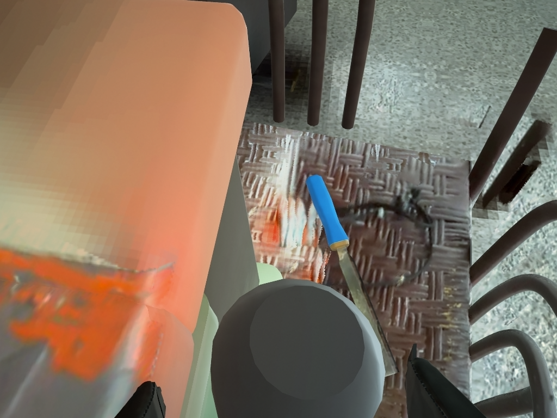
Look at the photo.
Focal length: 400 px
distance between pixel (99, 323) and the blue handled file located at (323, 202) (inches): 15.5
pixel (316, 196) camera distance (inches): 19.1
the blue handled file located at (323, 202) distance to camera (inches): 18.9
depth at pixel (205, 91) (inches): 5.6
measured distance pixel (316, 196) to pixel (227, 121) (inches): 13.2
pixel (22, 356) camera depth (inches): 3.8
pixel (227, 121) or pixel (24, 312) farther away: pixel (227, 121)
